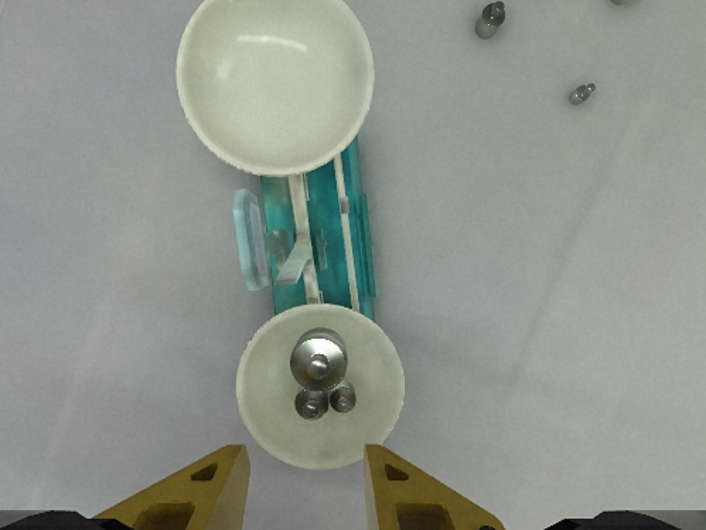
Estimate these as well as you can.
- Give me the direct distance from the small weight at 495,13 to the silver weight at 319,369.
- Approximately 22 cm
- Looking at this photo, what's the depth of the small weight at 495,13?
- Approximately 23 cm
- How far into the scene is point 418,235, counting from the camera?
- Approximately 25 cm
- Of the silver weight at 319,369 and point 324,510, which lies nearer to the camera?
- The silver weight at 319,369
- Which of point 491,116 and point 289,408 is at the front, depth-wise?
- Point 289,408
- What depth does the camera see point 617,352 at?
- Approximately 25 cm
- How far is it from point 324,510 over to point 617,352?
- Approximately 21 cm
